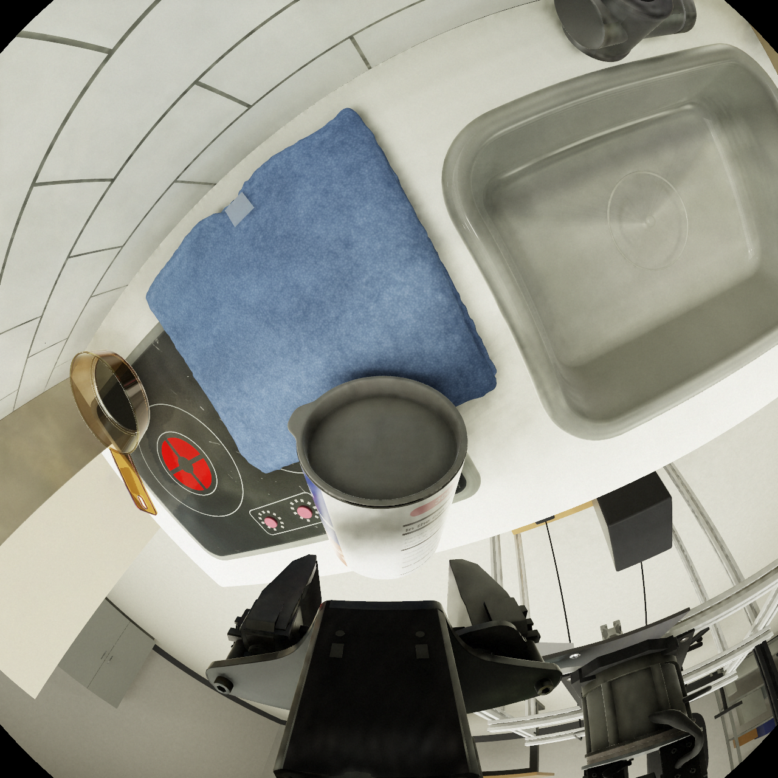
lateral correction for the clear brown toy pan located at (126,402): Left
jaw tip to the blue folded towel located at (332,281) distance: 5.2 inches
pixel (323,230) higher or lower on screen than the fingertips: Higher
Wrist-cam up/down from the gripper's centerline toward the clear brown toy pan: Up
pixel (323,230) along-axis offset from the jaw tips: 0.6 inches
